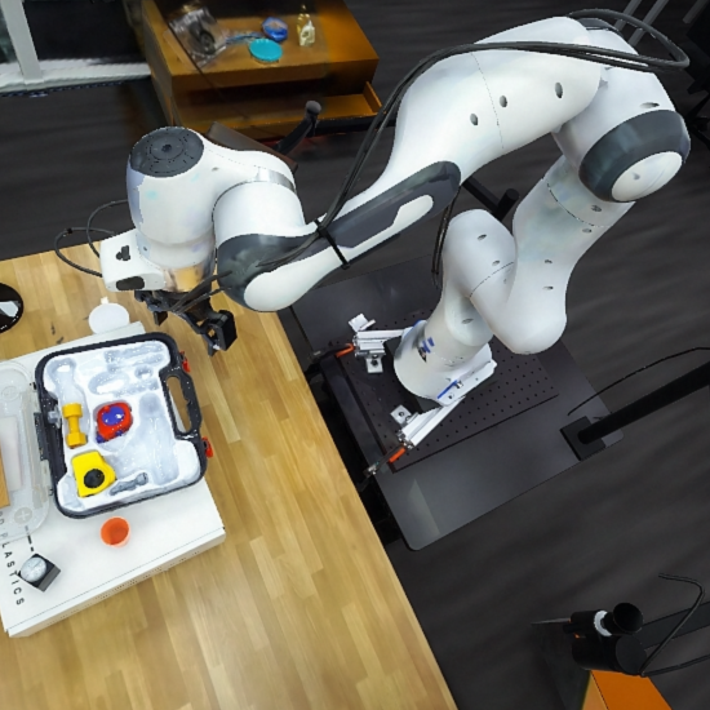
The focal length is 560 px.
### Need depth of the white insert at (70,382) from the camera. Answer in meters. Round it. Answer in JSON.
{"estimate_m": 0.92}

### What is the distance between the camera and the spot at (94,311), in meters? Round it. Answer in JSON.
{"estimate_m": 1.05}

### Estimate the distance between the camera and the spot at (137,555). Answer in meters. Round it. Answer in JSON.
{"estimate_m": 0.87}

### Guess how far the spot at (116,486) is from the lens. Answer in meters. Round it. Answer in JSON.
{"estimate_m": 0.86}

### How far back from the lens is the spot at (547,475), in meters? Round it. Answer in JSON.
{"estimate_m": 1.23}

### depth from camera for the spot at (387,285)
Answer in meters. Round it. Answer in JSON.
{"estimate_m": 1.34}

